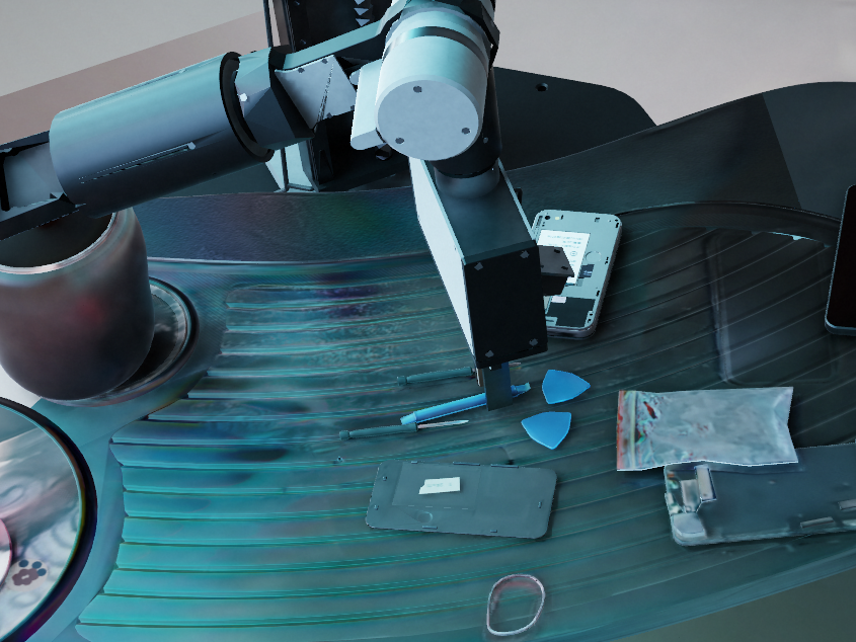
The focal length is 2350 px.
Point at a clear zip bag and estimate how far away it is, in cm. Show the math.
Position in the image: (675, 417)
Endpoints: (616, 430), (786, 425)
Size in pixels = √((786 - 616)² + (430 - 425)²) = 170 px
Actual size ≈ 10.4 cm
Distance = focal length × actual size / size in pixels = 2350 × 10.4 / 170 = 143.8 cm
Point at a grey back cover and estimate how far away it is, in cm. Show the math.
Position in the image: (482, 495)
Endpoints: (371, 492), (553, 503)
Size in pixels = √((553 - 371)² + (503 - 492)²) = 182 px
Actual size ≈ 11.2 cm
Distance = focal length × actual size / size in pixels = 2350 × 11.2 / 182 = 144.6 cm
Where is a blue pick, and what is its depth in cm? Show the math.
Position in the image: (551, 430)
Endpoints: (525, 430), (568, 430)
Size in pixels = 568 - 525 = 43 px
Actual size ≈ 2.6 cm
Distance = focal length × actual size / size in pixels = 2350 × 2.6 / 43 = 142.1 cm
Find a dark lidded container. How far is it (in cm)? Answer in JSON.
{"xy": [29, 326], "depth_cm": 146.1}
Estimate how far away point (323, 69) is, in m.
1.25
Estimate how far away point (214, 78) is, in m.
1.26
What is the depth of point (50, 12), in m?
2.97
